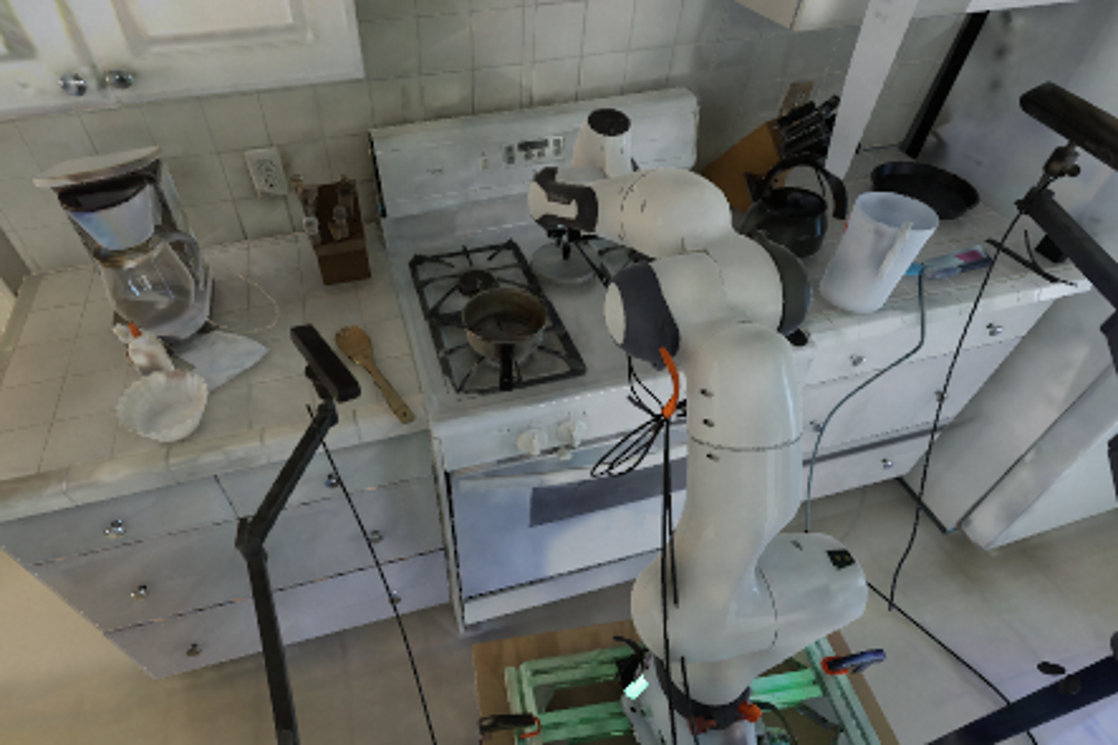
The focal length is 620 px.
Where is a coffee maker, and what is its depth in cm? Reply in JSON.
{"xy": [99, 183], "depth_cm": 103.9}
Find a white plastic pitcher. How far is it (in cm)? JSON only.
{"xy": [866, 271], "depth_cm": 120.0}
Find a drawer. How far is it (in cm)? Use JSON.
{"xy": [205, 637], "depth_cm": 145.5}
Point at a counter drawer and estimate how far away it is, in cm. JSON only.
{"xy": [114, 602], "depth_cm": 125.8}
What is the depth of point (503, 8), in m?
1.246
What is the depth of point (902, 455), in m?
1.837
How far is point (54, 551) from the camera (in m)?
1.101
